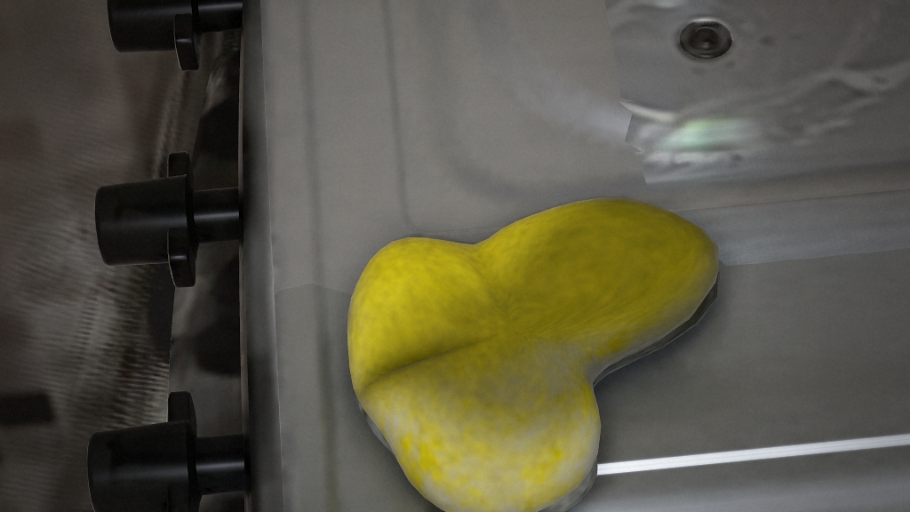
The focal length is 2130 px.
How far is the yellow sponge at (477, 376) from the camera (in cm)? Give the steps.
Actual span ~ 8.7 cm
Opposite edges: (356, 402), (685, 332)
Span in the image = sqrt((685 - 356)**2 + (402 - 332)**2) = 336 px
Depth = focal length * actual span / span in the image = 2130 * 8.7 / 336 = 55.2 cm
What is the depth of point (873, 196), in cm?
56.7
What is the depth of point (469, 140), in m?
0.60
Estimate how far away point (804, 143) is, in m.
0.59
